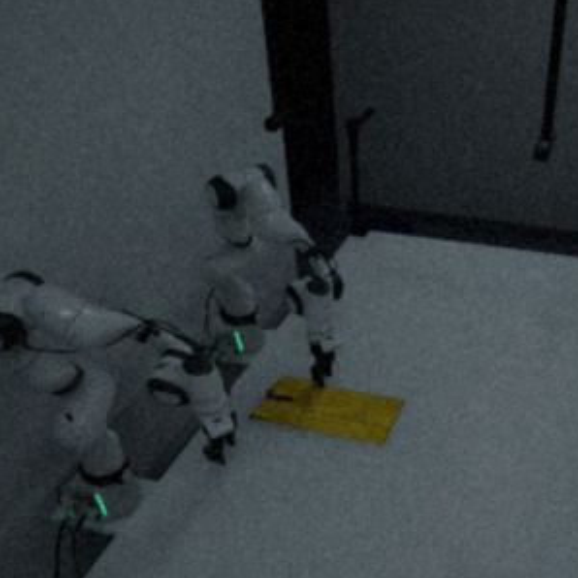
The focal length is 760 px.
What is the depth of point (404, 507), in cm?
200.7
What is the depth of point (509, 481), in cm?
207.1
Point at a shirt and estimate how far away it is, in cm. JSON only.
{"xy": [350, 414], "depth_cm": 229.6}
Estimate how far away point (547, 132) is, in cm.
153.1
